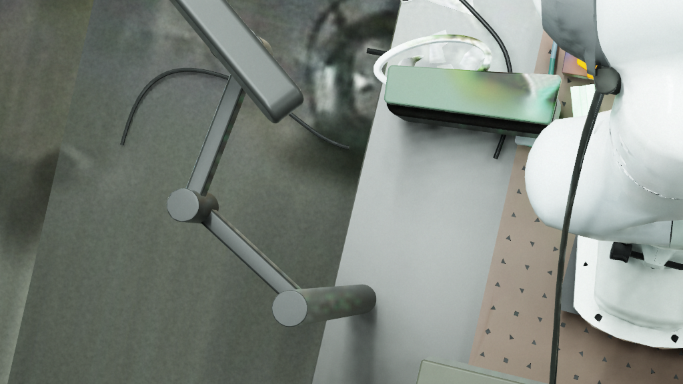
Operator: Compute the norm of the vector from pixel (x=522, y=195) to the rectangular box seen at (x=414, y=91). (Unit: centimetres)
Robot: 19 centimetres
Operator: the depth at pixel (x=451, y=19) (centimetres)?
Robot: 211 centimetres
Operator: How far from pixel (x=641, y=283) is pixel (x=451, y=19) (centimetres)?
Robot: 38 centimetres
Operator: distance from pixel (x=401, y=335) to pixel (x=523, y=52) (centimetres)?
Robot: 33 centimetres
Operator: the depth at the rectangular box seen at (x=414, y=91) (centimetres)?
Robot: 198 centimetres
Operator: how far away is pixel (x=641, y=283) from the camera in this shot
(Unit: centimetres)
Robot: 192 centimetres
